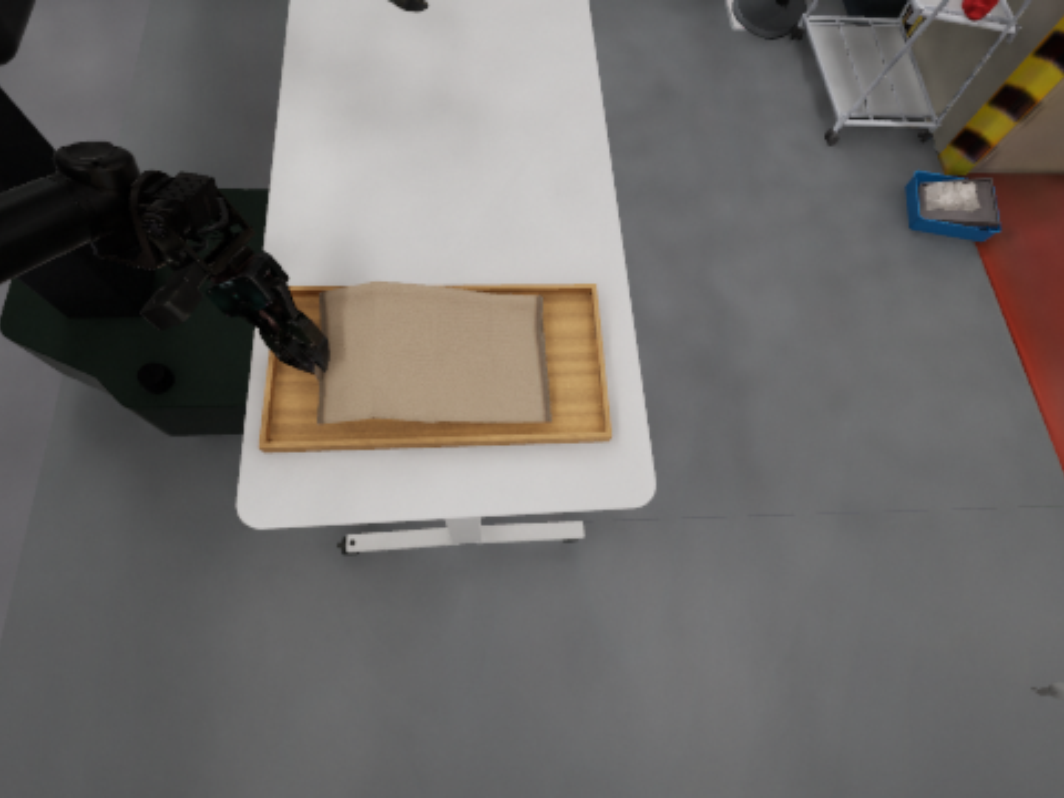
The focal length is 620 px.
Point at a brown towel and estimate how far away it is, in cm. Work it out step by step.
Position in the image: (380, 366)
Endpoints: (432, 286), (433, 423)
Size in the image = sqrt((433 - 432)^2 + (423 - 286)^2) = 137 px
Physical size: about 20.6 cm
Depth = focal length * physical size / size in the image = 620 * 20.6 / 137 = 93.2 cm
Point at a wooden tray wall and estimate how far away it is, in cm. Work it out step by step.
Position in the image: (482, 442)
Endpoints: (259, 447), (607, 437)
Size in the image = sqrt((607 - 259)^2 + (447 - 437)^2) = 348 px
Physical size: about 49.1 cm
Depth = focal length * physical size / size in the image = 620 * 49.1 / 348 = 87.5 cm
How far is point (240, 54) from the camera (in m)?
2.194
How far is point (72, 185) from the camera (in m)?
0.669
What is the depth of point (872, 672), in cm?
161.2
